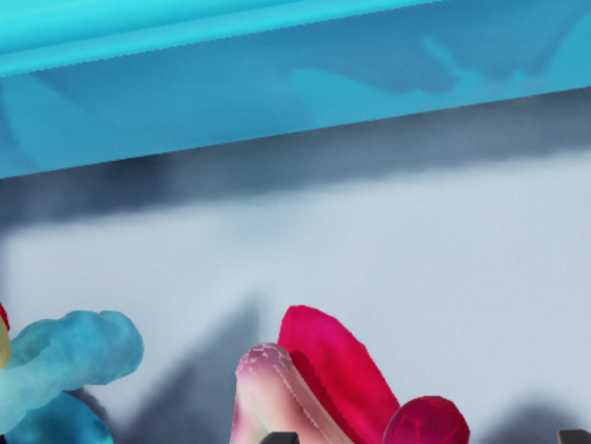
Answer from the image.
Taking depth into account, pixel (480, 74) and pixel (424, 13) are 25 mm apart.
From the camera's viewpoint, the closer of pixel (424, 13) and pixel (249, 369) is pixel (249, 369).
Along the camera's viewing axis, pixel (480, 74) is 181 mm out.
From the look of it, pixel (120, 13) is 152 mm from the camera.
The image puts pixel (304, 127) at a depth of 202 mm.
Seen from the camera, pixel (248, 362) lies at a depth of 127 mm.
